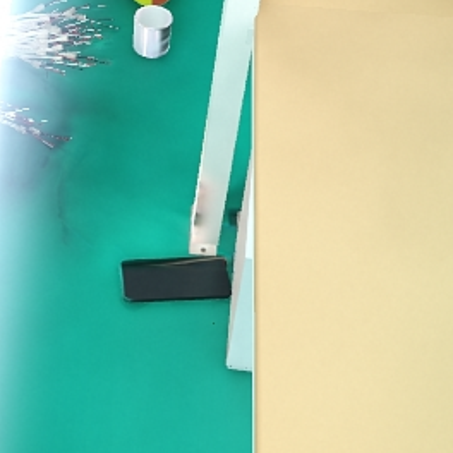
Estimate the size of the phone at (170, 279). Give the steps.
True size: about 16.1 cm
Edge pixels: (120, 281), (229, 277)
Apparent size = sqrt((229 - 120)^2 + (281 - 277)^2) = 109 px
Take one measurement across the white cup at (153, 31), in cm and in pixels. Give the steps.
True size: about 8.9 cm
Edge pixels: (153, 5), (153, 58)
Apparent size = 58 - 5 = 53 px
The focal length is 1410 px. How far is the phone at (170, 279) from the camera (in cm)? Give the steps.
Depth = focal length * true size / apparent size = 1410 * 16.1 / 109 = 208.3 cm
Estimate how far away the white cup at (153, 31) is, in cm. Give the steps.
Depth = focal length * true size / apparent size = 1410 * 8.9 / 53 = 236.8 cm
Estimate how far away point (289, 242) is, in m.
1.533
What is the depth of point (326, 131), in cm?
164.4
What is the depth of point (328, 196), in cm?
157.9
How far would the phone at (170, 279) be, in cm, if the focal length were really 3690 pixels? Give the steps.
Depth = focal length * true size / apparent size = 3690 * 16.1 / 109 = 545.0 cm
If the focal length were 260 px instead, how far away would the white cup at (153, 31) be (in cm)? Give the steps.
Depth = focal length * true size / apparent size = 260 * 8.9 / 53 = 43.7 cm
